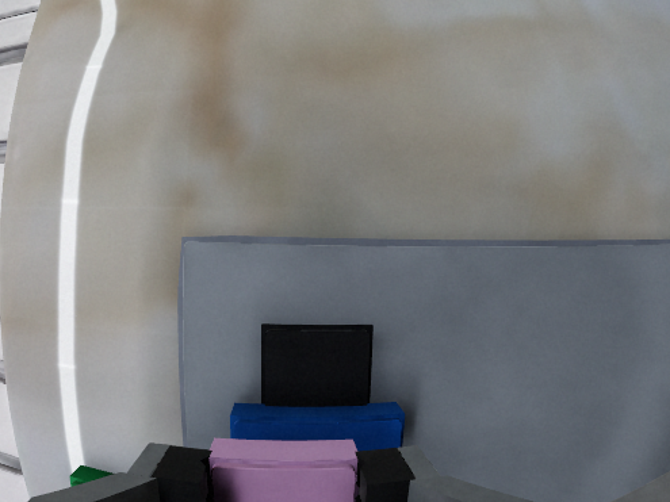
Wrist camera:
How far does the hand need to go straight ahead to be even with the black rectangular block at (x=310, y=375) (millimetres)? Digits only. 26
